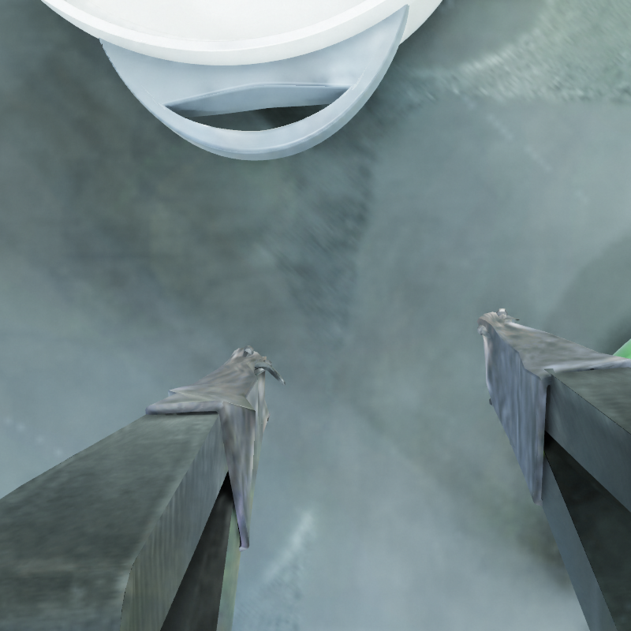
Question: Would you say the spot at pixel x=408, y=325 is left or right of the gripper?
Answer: Right, as far as I can tell.

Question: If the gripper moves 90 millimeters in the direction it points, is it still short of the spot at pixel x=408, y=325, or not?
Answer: No.

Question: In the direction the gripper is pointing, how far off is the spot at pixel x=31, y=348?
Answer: Something like 72 millimeters.

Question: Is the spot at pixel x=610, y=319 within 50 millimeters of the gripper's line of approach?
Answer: No.

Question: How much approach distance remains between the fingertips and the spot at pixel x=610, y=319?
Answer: Something like 57 millimeters.

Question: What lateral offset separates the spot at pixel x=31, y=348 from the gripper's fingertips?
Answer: Estimate: 82 millimeters to the left.

